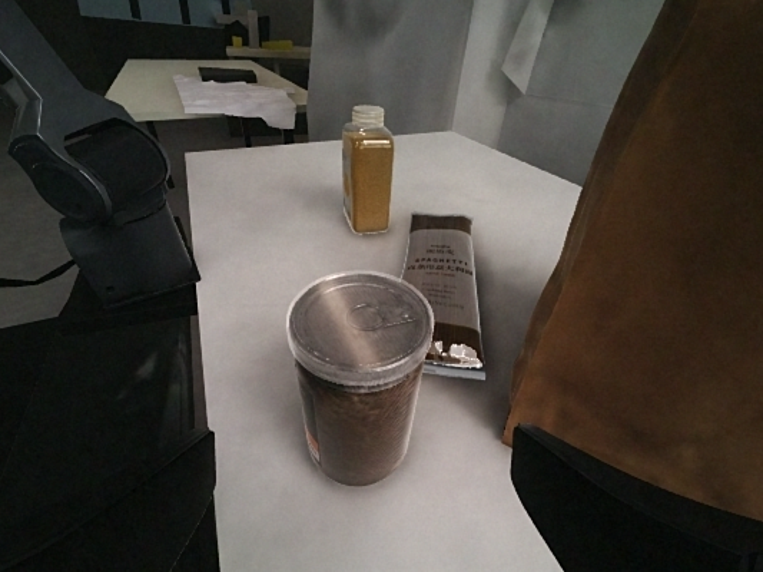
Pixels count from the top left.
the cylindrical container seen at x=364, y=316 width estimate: 6.3 centimeters.
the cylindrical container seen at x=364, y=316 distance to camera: 17.2 centimeters.
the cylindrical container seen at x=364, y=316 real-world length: 13.6 centimeters.
